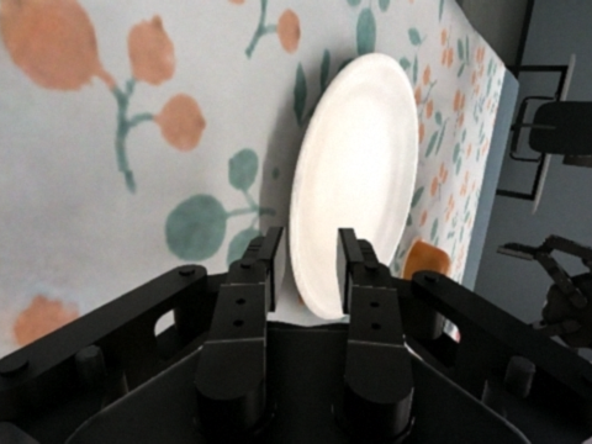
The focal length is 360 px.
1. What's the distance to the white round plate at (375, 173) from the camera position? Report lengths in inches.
12.3 in
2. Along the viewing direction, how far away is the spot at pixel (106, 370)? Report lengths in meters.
0.086 m
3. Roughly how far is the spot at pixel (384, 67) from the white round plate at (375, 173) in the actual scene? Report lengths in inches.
3.6 in
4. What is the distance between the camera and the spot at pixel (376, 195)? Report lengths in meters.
0.325 m
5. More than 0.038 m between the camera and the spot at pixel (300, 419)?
yes
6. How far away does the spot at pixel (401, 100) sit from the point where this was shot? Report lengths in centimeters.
30.1 cm
